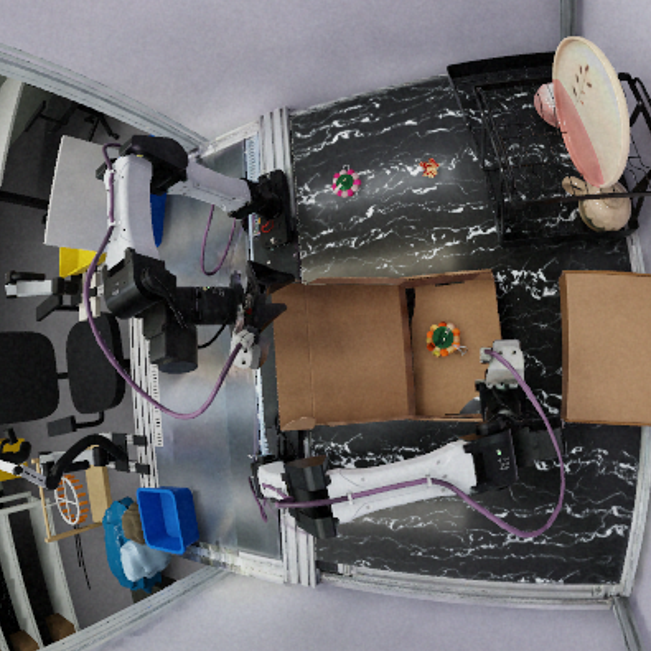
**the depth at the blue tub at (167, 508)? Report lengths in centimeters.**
about 104.7 centimeters

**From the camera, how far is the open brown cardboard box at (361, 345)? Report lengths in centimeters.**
about 72.8 centimeters

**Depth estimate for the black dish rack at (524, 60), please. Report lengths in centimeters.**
about 67.6 centimeters

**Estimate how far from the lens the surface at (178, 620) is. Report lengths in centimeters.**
about 69.5 centimeters

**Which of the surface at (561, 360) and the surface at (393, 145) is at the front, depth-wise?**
the surface at (561, 360)

